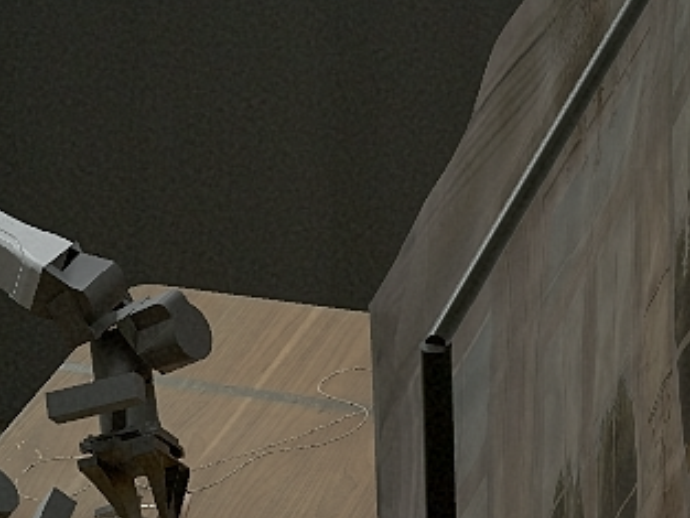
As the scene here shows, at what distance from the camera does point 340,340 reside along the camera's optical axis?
14.251ft

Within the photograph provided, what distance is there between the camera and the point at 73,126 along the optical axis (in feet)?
18.852

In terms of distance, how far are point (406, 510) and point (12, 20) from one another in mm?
2957

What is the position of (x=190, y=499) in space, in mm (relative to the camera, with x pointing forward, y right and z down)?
(3932, -151, 235)

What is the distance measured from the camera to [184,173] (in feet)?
18.814

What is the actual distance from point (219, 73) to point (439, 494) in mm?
2976

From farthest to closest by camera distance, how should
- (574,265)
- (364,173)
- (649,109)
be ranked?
(364,173)
(649,109)
(574,265)

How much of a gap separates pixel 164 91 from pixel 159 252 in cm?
25.5

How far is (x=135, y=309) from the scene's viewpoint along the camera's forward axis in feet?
12.558

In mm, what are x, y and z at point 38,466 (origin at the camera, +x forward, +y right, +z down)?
(4095, -312, 211)

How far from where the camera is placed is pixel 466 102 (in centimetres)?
554.6

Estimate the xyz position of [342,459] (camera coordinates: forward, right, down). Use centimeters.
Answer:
(409.6, -0.2, 20.5)

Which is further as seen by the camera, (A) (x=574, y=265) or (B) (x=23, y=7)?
(B) (x=23, y=7)

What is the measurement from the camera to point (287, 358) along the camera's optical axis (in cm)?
430.7

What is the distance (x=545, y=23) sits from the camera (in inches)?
124.16

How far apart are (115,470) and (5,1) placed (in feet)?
6.488

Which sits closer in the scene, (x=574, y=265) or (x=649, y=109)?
(x=574, y=265)

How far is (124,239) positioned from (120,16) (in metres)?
0.346

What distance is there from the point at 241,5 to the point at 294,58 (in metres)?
0.105

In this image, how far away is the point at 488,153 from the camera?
3001 millimetres

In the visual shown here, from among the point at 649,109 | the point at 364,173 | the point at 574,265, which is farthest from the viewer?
the point at 364,173

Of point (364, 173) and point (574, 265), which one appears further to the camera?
point (364, 173)

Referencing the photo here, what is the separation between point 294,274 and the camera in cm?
573.4
